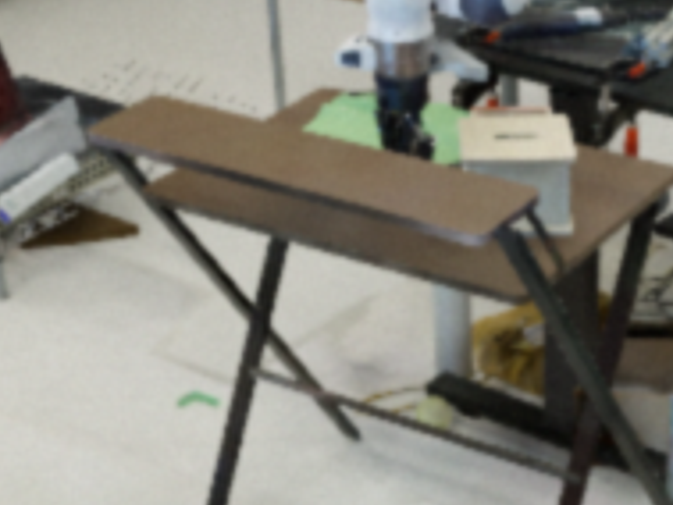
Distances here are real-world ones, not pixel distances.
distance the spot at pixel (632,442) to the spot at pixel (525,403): 0.69 m
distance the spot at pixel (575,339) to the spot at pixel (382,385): 1.14 m
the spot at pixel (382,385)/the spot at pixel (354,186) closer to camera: the spot at pixel (354,186)
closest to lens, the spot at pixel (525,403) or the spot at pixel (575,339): the spot at pixel (575,339)
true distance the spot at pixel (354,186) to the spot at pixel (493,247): 0.23 m
